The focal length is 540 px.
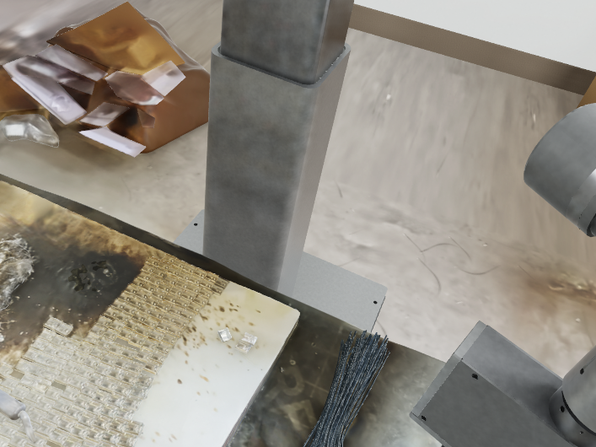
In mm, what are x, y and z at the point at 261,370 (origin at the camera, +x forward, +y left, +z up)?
(625, 42, -171)

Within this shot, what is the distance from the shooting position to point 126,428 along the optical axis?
0.550 m

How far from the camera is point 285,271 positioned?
0.948 metres

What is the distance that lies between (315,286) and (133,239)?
60.5 centimetres

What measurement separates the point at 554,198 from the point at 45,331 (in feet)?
1.816

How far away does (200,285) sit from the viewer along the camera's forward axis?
695mm

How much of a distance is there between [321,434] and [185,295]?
0.781 feet

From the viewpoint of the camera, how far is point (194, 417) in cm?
57.2

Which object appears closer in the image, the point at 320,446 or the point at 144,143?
the point at 320,446

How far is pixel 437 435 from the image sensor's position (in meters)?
0.392

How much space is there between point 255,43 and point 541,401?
0.506 m

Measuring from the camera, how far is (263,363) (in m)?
0.632

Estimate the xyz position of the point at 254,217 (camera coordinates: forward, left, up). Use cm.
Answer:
(83.7, 6.9, 1.0)

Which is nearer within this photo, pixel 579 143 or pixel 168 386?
pixel 579 143

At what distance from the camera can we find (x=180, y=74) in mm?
2027

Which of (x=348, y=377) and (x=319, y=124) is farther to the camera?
(x=319, y=124)

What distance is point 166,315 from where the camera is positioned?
0.656m
